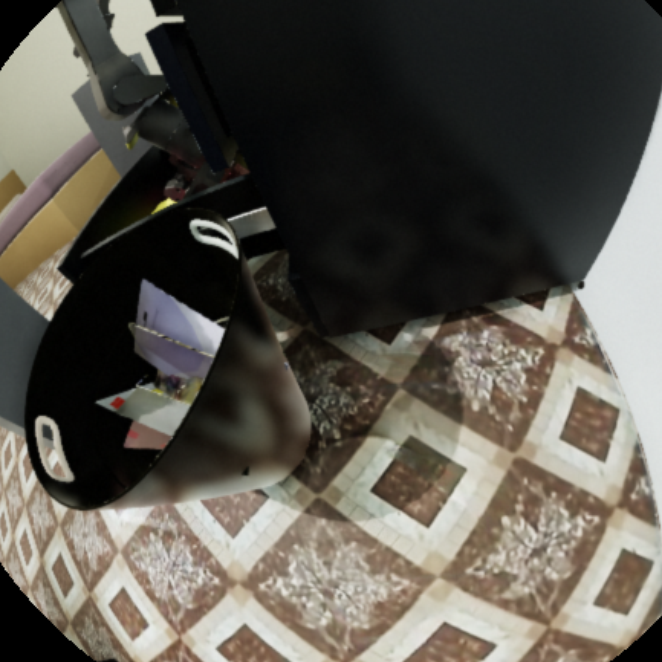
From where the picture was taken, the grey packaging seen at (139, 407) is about twenty-six centimetres away.
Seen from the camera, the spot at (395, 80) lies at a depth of fifteen centimetres.
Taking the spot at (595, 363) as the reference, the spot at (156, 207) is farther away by thirteen centimetres.
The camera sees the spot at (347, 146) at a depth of twenty centimetres.
